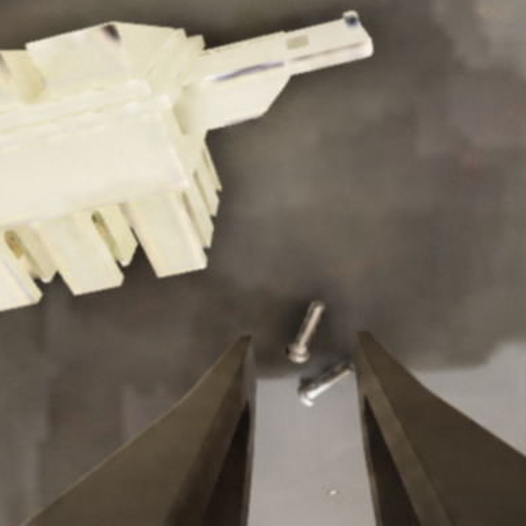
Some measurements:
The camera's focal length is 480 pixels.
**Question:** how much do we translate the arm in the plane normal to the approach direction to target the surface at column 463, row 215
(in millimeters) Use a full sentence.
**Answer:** The offset is 36 mm to the right and 33 mm up.

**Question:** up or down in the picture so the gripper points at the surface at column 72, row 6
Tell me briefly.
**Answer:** Go up.

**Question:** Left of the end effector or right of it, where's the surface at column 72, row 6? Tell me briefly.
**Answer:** Left, that's it.

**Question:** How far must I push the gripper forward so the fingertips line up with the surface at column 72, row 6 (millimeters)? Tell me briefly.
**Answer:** That'd be 7 mm.

